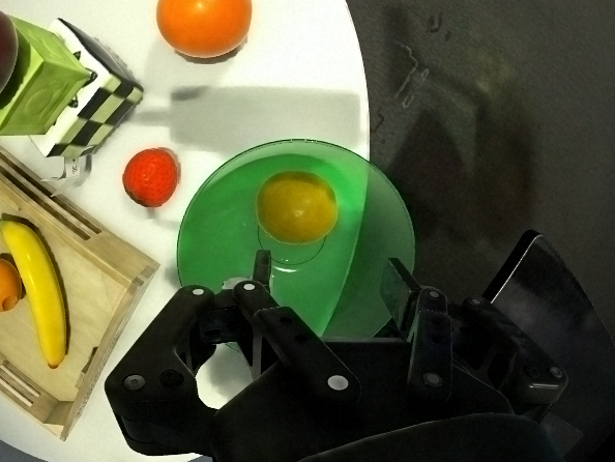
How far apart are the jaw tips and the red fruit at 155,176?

Approximately 143 millimetres.

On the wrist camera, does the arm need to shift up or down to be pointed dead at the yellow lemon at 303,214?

Up.

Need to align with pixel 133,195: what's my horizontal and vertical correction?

Left by 137 millimetres, up by 22 millimetres.

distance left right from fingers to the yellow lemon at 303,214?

Left by 8 millimetres.

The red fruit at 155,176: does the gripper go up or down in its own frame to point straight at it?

Up.

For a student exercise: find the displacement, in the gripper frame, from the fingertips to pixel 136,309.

Left by 166 millimetres, down by 100 millimetres, forward by 100 millimetres.

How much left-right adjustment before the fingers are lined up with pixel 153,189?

Left by 119 millimetres.

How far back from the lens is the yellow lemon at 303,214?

Approximately 214 millimetres.

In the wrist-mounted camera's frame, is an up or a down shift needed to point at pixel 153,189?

Up.

